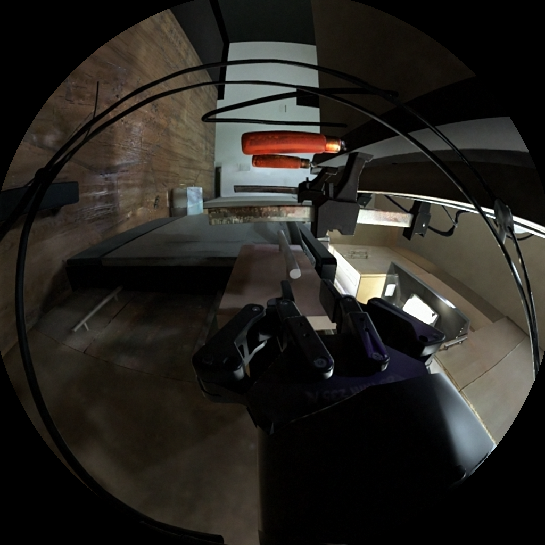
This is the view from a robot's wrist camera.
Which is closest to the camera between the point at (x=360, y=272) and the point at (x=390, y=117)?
The point at (x=390, y=117) is the nearer one.
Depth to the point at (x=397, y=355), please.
Looks like 7.5 centimetres.
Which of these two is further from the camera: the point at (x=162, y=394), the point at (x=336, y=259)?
That's the point at (x=336, y=259).
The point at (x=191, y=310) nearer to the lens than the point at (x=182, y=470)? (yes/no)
no
